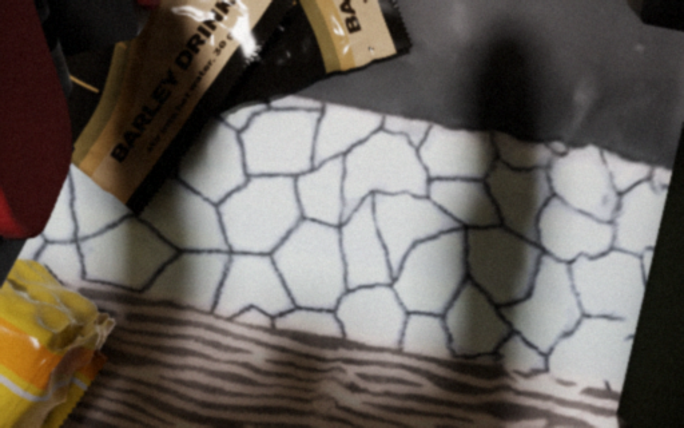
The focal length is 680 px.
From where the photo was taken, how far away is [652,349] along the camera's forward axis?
0.272m

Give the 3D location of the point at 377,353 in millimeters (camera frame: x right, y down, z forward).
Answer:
(15, 59, 286)

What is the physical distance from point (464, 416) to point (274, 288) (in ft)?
0.318

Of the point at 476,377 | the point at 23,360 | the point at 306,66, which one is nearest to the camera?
the point at 23,360

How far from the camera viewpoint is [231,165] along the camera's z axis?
280 millimetres

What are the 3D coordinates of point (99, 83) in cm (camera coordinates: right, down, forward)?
(-9.0, -4.9, 25.4)

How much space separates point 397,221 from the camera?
11.16 inches

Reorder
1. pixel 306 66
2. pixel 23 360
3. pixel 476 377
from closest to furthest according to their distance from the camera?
pixel 23 360 → pixel 306 66 → pixel 476 377

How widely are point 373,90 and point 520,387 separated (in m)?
0.139

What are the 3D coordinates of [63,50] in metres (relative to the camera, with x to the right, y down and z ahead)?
(-0.052, -0.031, 0.128)

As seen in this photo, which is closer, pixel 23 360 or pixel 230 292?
pixel 23 360

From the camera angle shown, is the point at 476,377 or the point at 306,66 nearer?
the point at 306,66

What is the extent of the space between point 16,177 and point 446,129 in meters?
0.223

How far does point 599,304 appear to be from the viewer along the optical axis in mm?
288

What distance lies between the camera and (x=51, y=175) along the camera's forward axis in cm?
8.6

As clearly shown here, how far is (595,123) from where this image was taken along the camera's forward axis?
0.284 metres

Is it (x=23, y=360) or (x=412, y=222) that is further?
(x=412, y=222)

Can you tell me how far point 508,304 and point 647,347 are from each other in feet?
0.187

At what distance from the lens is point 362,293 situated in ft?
0.933

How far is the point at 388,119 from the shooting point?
0.281 meters

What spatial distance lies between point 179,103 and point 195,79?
11mm

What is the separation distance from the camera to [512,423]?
290 mm

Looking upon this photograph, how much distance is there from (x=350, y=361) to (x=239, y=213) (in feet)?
0.254
